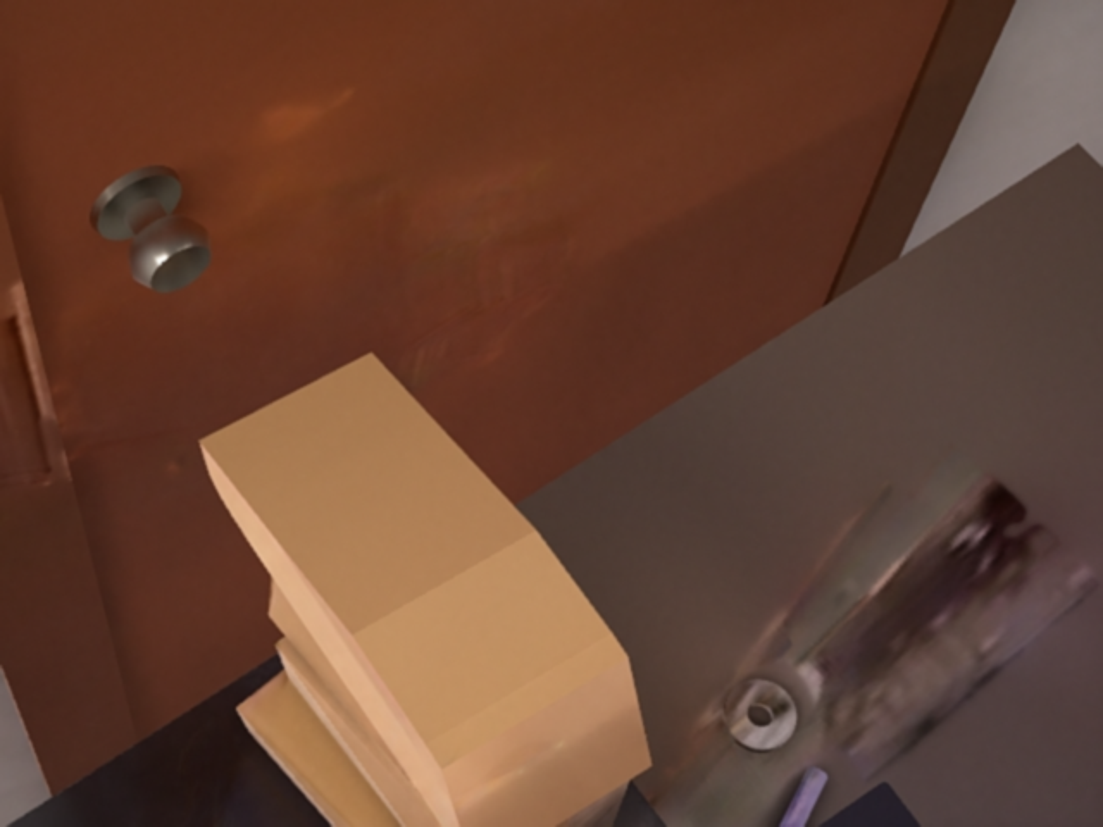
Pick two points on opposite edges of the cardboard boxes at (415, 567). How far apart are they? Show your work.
True span ≈ 27.8 cm
Edge pixels: (295, 391), (581, 809)
Span in pixels = √((581 − 295)² + (809 − 391)²) = 506 px
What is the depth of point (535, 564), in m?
1.039
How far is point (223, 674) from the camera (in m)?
1.948
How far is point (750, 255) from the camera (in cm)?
187.8
